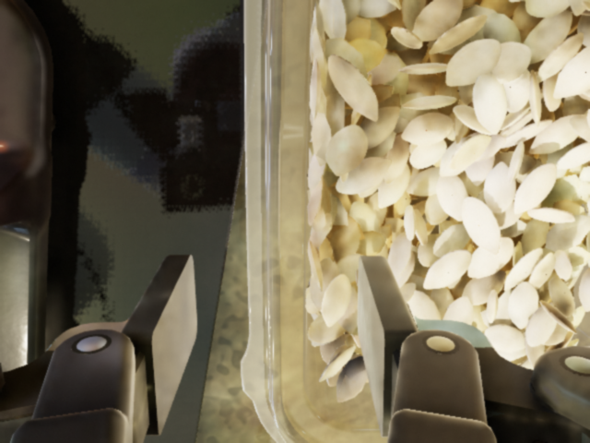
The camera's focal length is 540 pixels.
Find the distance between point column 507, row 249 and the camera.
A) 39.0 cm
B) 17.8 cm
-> B)
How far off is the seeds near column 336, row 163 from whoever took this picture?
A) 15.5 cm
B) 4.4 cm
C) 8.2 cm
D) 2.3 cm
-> A)
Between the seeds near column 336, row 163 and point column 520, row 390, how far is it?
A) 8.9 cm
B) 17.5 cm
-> A)
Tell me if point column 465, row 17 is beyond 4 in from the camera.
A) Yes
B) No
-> A)
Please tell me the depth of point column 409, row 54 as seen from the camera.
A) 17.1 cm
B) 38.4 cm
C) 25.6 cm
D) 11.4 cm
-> A)
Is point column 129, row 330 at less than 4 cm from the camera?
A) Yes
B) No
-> B)
